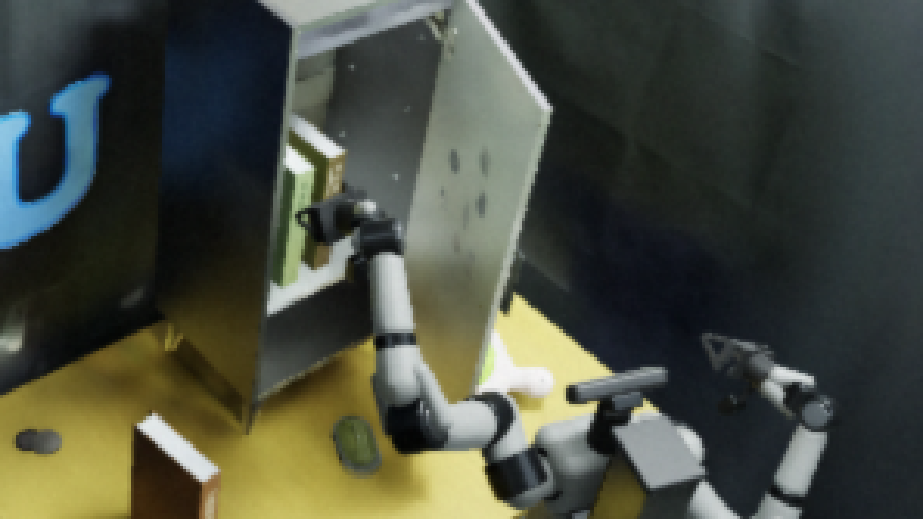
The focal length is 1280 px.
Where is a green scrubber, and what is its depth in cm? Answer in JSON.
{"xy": [362, 464], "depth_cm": 243.7}
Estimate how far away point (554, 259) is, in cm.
337.9
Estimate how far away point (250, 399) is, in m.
2.377
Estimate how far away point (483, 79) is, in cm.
209.0
